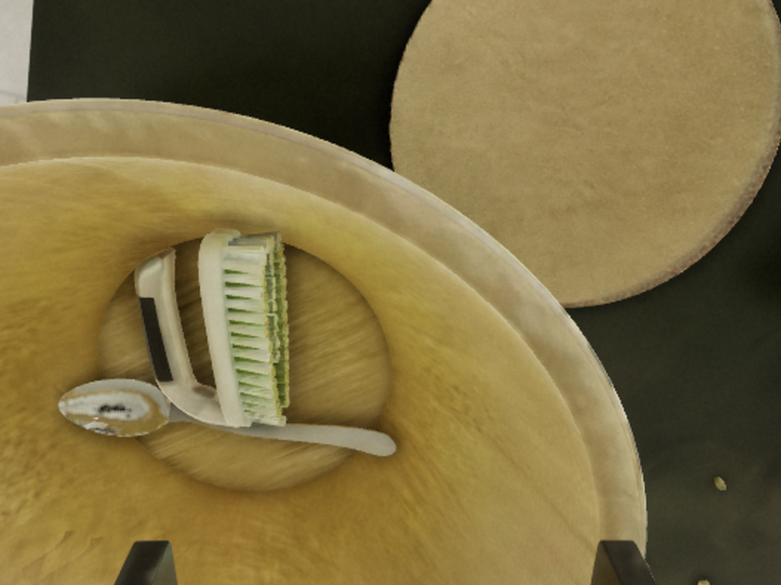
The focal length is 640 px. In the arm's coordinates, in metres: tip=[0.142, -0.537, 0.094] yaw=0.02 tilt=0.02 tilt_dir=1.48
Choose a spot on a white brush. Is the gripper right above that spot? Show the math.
White brush: at (249, 393)
Spot straight below the gripper: (375, 273)
Gap right in the image ≈ -0.059 m
Gap up in the image ≈ -0.057 m
Image right, in the arm's axes = (cos(yaw), sin(yaw)) = (cos(0.02), sin(0.02)) = (1.000, 0.020)
Image up, in the arm's axes = (-sin(yaw), cos(yaw)) = (-0.020, 1.000)
Move = gap right · image right + gap up · image up = -0.059 · (1.000, 0.020) + (-0.057) · (-0.020, 1.000) = (-0.058, -0.058) m
Goal = tip + move = (0.142, -0.537) + (-0.058, -0.058) = (0.084, -0.595) m
Distance to move = √((-0.058)² + (-0.058)²) = 0.082 m
Lined up (within 0.02 m)? 0.082 ≥ 0.02, so no
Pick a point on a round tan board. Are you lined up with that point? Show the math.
Round tan board: at (503, 101)
Spot straight below the gripper: (375, 273)
Gap right in the image ≈ 0.058 m
Gap up in the image ≈ 0.071 m
Image right, in the arm's axes = (cos(yaw), sin(yaw)) = (cos(0.02), sin(0.02)) = (1.000, 0.020)
Image up, in the arm's axes = (-sin(yaw), cos(yaw)) = (-0.020, 1.000)
Move = gap right · image right + gap up · image up = 0.058 · (1.000, 0.020) + 0.071 · (-0.020, 1.000) = (0.057, 0.072) m
Goal = tip + move = (0.142, -0.537) + (0.057, 0.072) = (0.199, -0.465) m
Distance to move = √(0.057² + 0.072²) = 0.092 m
Lined up (within 0.02 m)? 0.092 ≥ 0.02, so no
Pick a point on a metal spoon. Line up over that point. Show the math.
Metal spoon: at (143, 415)
Spot straight below the gripper: (375, 273)
Gap right in the image ≈ -0.122 m
Gap up in the image ≈ -0.088 m
Image right, in the arm's axes = (cos(yaw), sin(yaw)) = (cos(0.02), sin(0.02)) = (1.000, 0.020)
Image up, in the arm's axes = (-sin(yaw), cos(yaw)) = (-0.020, 1.000)
Move = gap right · image right + gap up · image up = -0.122 · (1.000, 0.020) + (-0.088) · (-0.020, 1.000) = (-0.120, -0.090) m
Goal = tip + move = (0.142, -0.537) + (-0.120, -0.090) = (0.022, -0.627) m
Distance to move = √((-0.120)² + (-0.090)²) = 0.150 m
Lined up before moving (within 0.02 m)? 0.150 ≥ 0.02, so no
